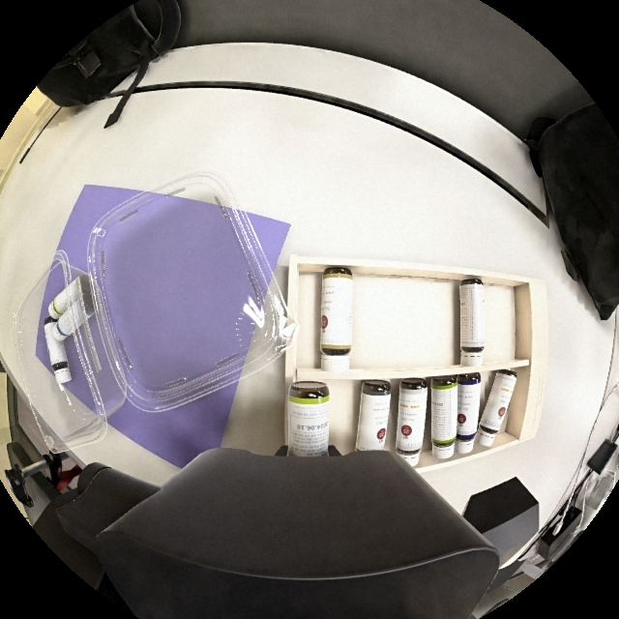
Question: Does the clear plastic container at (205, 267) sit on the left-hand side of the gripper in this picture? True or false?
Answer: true

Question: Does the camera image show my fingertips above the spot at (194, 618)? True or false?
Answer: true

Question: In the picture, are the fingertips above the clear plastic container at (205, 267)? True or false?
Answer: false

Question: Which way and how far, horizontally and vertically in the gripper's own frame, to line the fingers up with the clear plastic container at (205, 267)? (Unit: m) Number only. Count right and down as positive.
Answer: [-0.074, -0.114]

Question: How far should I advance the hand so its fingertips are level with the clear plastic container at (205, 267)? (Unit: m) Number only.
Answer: 0.049

